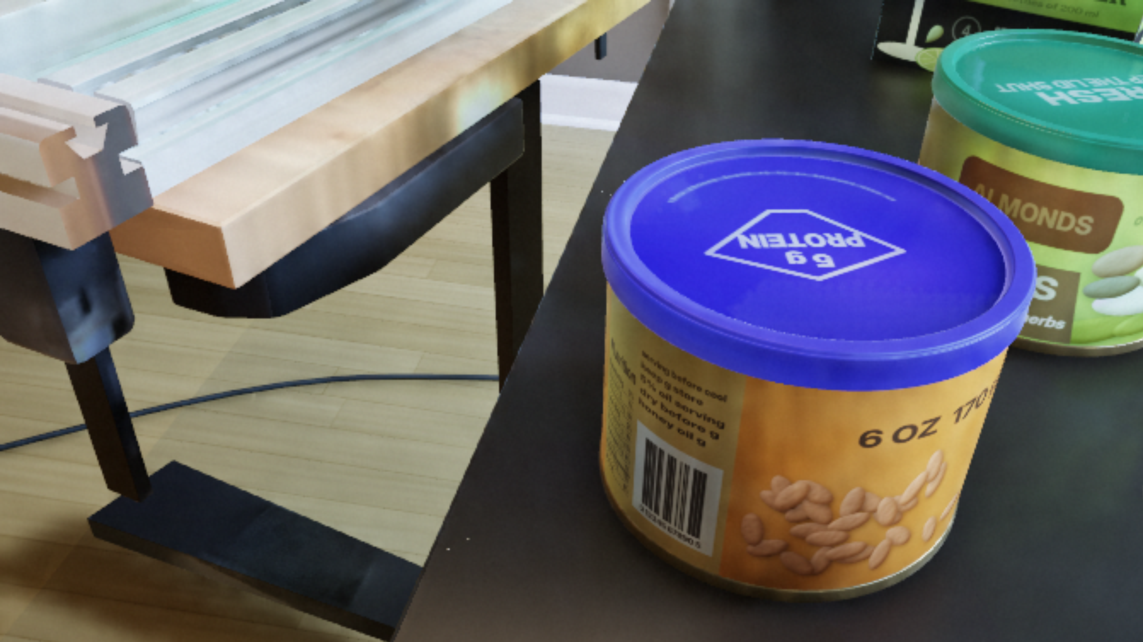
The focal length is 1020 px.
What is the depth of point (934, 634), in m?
0.207
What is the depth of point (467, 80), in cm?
49.5
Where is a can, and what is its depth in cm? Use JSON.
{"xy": [750, 475], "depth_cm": 19.2}
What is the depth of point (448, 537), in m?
0.221
